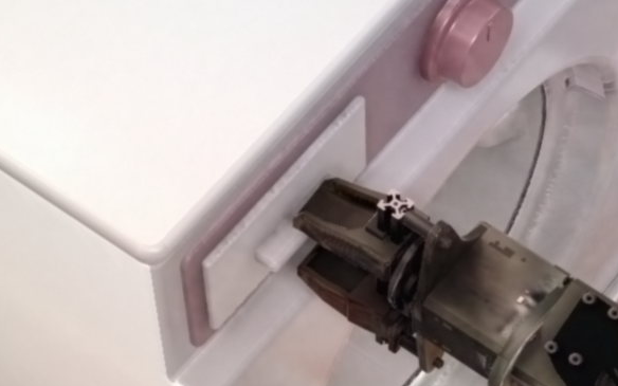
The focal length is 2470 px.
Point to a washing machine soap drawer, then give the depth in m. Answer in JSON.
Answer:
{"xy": [267, 236], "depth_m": 0.980}

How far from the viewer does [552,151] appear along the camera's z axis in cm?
129.4

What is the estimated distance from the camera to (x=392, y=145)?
1.06 metres

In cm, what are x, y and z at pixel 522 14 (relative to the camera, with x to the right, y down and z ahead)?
(9.5, -7.9, 109.6)

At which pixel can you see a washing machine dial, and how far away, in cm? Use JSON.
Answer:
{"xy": [457, 55], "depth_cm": 102.0}

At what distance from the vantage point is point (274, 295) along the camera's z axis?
102.0 centimetres

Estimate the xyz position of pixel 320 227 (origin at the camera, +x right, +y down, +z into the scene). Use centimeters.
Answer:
(0.4, 1.4, 95.6)

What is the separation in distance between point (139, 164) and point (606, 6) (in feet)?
0.98

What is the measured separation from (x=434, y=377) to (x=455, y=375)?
0.042 feet

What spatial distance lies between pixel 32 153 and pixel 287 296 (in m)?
0.14

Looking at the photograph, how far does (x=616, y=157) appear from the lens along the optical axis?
1292 mm

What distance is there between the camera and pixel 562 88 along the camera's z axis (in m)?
1.25

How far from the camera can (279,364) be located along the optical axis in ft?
3.40

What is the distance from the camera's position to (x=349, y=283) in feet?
3.23

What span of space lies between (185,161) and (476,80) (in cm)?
16.0

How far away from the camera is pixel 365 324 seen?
0.99m
